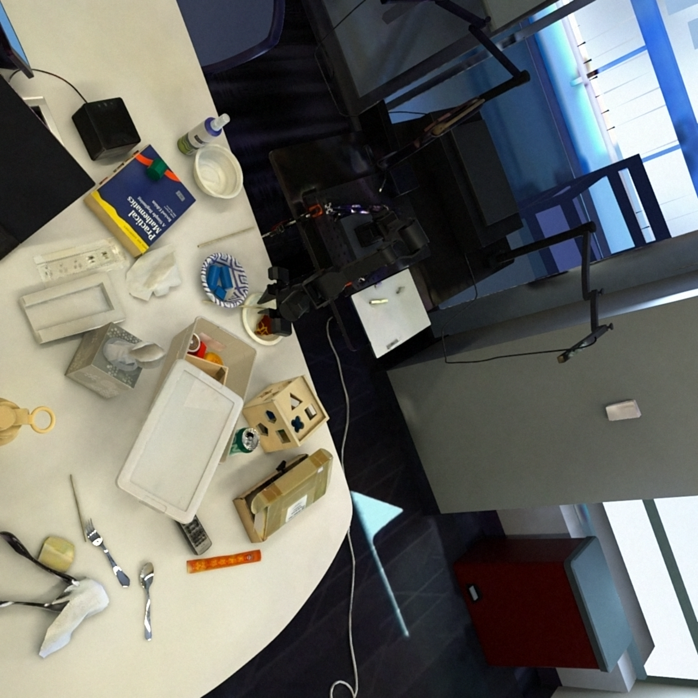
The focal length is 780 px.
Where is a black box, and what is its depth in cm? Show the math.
Pixel: (106, 116)
Edges: (93, 101), (118, 154)
Size in pixels = sqrt((118 - 93)^2 + (154 - 101)^2) = 59 px
Actual size: about 13.8 cm
Distance from the camera = focal length * actual size / size in pixels = 780 * 13.8 / 59 = 182.4 cm
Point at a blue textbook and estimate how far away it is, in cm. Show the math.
Pixel: (134, 209)
Edges: (114, 170), (167, 229)
Size in pixels = sqrt((167 - 114)^2 + (229 - 170)^2) = 79 px
Actual size: about 18.6 cm
Distance from the camera = focal length * actual size / size in pixels = 780 * 18.6 / 79 = 183.6 cm
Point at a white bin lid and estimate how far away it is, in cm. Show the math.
Pixel: (197, 426)
Edges: (149, 508), (212, 378)
Size in pixels = sqrt((212 - 149)^2 + (508 - 378)^2) = 144 px
Actual size: about 33.7 cm
Distance from the camera = focal length * actual size / size in pixels = 780 * 33.7 / 144 = 182.5 cm
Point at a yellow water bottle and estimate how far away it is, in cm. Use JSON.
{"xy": [14, 415], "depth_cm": 138.3}
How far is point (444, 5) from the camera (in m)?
2.216
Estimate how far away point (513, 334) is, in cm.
314.3
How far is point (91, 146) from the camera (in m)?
1.873
